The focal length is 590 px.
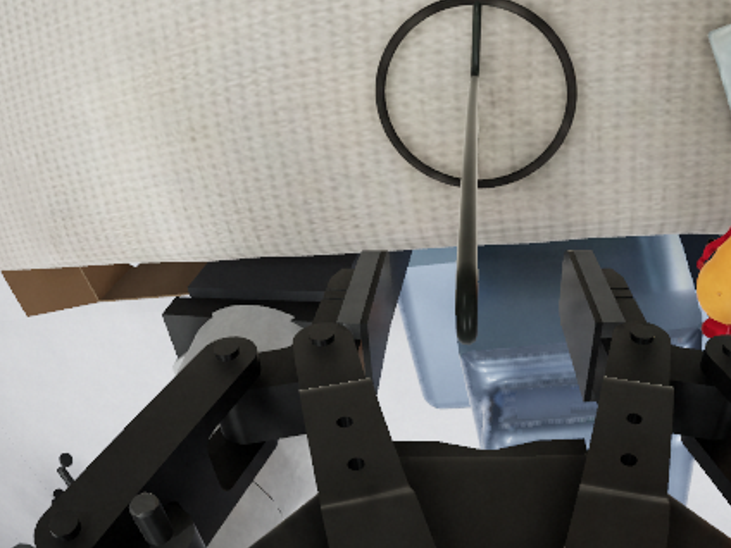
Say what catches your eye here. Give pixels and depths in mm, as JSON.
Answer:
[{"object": "black toilet paper stand", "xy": [464, 333], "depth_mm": 143}]

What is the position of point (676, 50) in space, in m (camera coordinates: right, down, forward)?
(0.191, -0.139, 0.309)

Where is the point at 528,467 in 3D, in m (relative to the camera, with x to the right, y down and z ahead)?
(0.024, 0.029, 0.082)

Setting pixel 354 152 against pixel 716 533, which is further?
pixel 354 152

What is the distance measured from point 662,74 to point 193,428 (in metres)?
0.34

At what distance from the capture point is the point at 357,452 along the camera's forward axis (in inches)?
3.19

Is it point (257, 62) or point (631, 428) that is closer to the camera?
point (631, 428)

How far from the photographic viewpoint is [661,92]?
1.066 ft

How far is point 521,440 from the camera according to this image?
47.8 centimetres

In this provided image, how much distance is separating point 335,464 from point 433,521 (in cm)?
1.6

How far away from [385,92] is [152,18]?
0.18 m

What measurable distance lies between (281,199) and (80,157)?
0.611ft

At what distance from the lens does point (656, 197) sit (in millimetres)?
363

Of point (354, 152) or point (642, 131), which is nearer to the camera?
point (642, 131)

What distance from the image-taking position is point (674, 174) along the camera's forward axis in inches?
13.82

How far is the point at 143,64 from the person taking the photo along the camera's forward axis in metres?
0.39

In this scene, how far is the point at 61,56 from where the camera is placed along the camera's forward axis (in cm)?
40.5

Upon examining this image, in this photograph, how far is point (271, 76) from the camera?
0.38 meters
